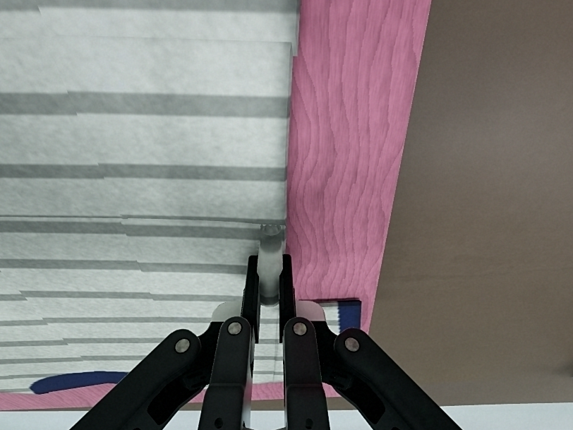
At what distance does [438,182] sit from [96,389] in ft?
1.212

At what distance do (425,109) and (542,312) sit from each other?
0.346 m

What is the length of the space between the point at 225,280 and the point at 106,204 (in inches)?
2.75

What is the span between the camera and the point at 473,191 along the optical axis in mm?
237

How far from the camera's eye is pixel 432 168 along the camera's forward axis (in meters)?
0.222

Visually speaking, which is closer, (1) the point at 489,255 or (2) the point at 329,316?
(2) the point at 329,316

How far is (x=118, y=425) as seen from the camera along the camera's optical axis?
2.88 inches

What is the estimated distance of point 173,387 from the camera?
101 mm

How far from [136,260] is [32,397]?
26.4 cm

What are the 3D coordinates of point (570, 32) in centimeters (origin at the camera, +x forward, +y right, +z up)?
(17.0, 17.6, 11.3)

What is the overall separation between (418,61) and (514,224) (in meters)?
0.254

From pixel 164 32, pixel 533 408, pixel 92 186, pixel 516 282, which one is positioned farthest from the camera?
pixel 533 408

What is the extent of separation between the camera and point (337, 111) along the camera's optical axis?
0.098 m

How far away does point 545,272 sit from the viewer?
30.5cm

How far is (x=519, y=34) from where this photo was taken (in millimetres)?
169

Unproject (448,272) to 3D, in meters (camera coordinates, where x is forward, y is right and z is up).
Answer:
(0.301, 0.182, -0.065)

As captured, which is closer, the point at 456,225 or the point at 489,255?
the point at 456,225

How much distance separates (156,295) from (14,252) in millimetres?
73

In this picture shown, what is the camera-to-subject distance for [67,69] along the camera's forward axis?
0.082 meters

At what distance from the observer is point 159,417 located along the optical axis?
9.3cm

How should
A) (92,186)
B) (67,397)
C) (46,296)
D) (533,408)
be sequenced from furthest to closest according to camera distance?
1. (533,408)
2. (67,397)
3. (46,296)
4. (92,186)

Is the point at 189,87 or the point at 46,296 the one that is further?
the point at 46,296

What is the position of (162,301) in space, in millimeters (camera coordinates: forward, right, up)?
(156, -76, -52)
